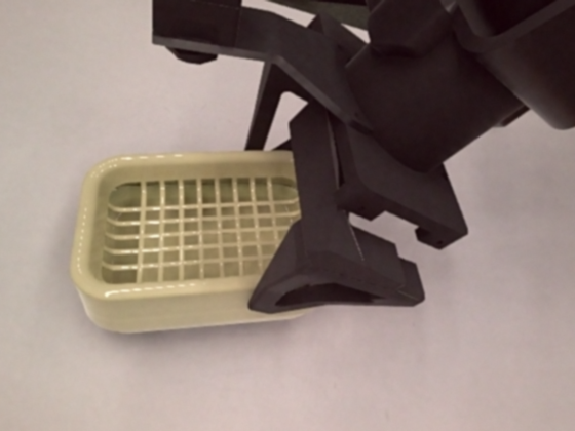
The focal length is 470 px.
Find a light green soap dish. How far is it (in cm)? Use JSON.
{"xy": [133, 301], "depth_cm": 20.6}
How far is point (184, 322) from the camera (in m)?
0.23
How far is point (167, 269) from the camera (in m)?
0.27
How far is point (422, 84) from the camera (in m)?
0.16
